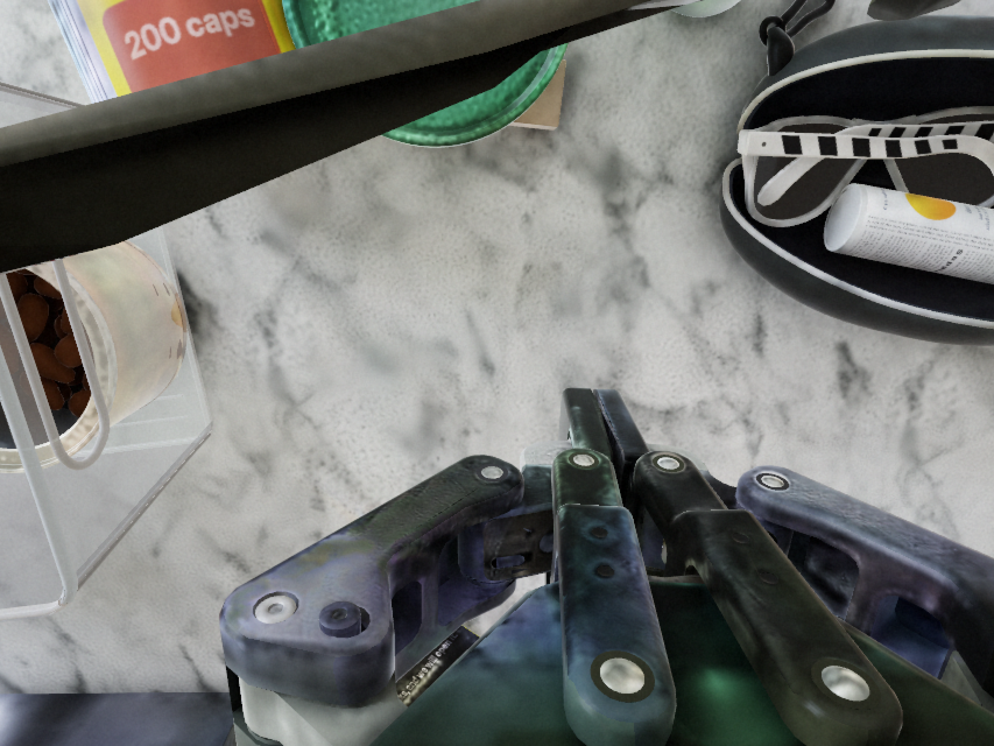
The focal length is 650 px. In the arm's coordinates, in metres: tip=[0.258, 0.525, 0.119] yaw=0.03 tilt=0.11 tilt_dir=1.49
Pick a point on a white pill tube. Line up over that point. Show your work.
White pill tube: pixel (945, 227)
Spot straight below the gripper: (539, 327)
Offset right in the image ≈ 0.152 m
Offset up in the image ≈ 0.051 m
Image right, in the arm's axes = (cos(yaw), sin(yaw)) = (cos(0.03), sin(0.03)) = (1.000, 0.030)
Image up, in the arm's axes = (-sin(yaw), cos(yaw)) = (-0.030, 1.000)
Move = offset right · image right + offset up · image up = 0.152 · (1.000, 0.030) + 0.051 · (-0.030, 1.000) = (0.150, 0.056) m
Goal = tip + move = (0.258, 0.525) + (0.150, 0.056) = (0.408, 0.581) m
Distance to move = √(0.150² + 0.056²) = 0.160 m
Lined up to begin with (within 0.02 m)? 0.160 ≥ 0.02, so no
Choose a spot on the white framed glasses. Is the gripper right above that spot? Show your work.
White framed glasses: pixel (989, 152)
Spot straight below the gripper: (539, 327)
Offset right in the image ≈ 0.164 m
Offset up in the image ≈ 0.079 m
Image right, in the arm's axes = (cos(yaw), sin(yaw)) = (cos(0.03), sin(0.03)) = (1.000, 0.030)
Image up, in the arm's axes = (-sin(yaw), cos(yaw)) = (-0.030, 1.000)
Move = offset right · image right + offset up · image up = 0.164 · (1.000, 0.030) + 0.079 · (-0.030, 1.000) = (0.162, 0.084) m
Goal = tip + move = (0.258, 0.525) + (0.162, 0.084) = (0.420, 0.609) m
Distance to move = √(0.162² + 0.084²) = 0.182 m
Lined up (within 0.02 m)? 0.182 ≥ 0.02, so no
